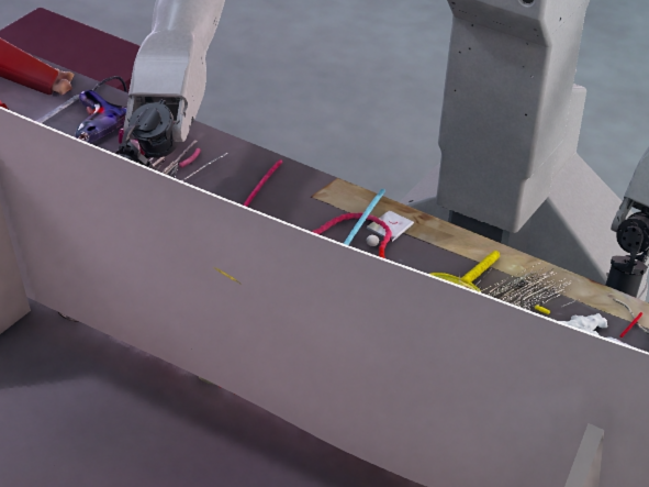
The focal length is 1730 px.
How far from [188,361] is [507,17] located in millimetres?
835

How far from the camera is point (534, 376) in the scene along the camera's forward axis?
2008 mm

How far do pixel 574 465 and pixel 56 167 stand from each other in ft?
2.545

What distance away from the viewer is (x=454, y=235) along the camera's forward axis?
2745 millimetres

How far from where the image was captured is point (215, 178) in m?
2.834

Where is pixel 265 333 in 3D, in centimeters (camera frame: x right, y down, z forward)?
(-7.7, 11.7, 225.2)

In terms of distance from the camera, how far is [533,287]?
103.83 inches

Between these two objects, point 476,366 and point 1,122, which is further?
point 1,122

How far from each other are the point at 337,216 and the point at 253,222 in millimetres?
686

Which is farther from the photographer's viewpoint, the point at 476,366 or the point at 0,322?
the point at 0,322

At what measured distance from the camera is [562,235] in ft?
10.807

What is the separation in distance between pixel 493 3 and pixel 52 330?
898mm

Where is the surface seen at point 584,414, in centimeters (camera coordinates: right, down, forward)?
(30.2, 19.9, 201.1)

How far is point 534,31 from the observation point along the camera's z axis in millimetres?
2833

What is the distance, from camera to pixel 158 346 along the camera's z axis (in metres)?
2.428

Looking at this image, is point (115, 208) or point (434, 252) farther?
point (434, 252)

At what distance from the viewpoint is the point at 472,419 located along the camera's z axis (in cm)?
212.8
